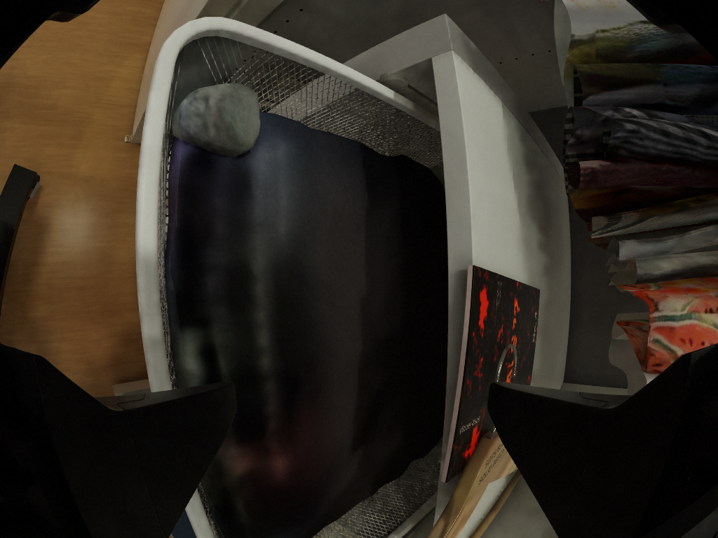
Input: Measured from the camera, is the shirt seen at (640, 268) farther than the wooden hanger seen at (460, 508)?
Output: Yes
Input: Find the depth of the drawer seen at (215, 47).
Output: That's 15.3 centimeters.
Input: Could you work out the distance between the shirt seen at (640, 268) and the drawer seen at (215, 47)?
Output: Close to 37.7 centimeters.
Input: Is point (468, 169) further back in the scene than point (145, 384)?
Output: No
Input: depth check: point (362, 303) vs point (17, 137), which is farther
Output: The farther one is point (17, 137).
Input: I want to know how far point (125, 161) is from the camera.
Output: Close to 70.6 centimeters.
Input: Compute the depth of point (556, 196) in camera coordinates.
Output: The depth is 47.9 centimeters.
